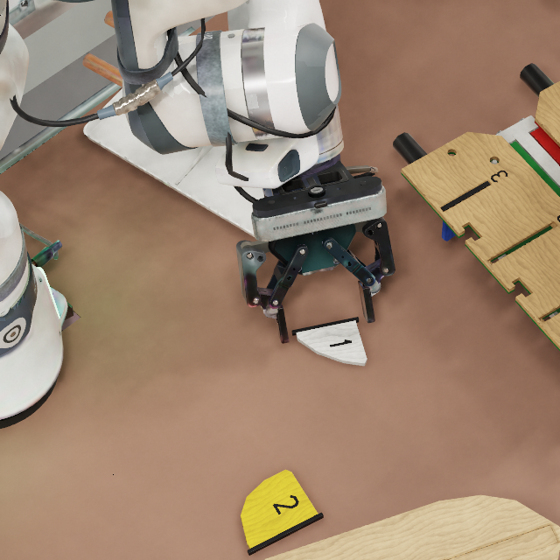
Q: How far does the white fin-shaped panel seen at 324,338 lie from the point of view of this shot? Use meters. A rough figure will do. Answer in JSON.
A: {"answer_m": 1.9}
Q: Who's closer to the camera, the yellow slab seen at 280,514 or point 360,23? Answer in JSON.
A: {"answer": "yellow slab seen at 280,514"}
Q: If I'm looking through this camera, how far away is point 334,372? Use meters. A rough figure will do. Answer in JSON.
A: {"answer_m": 1.9}
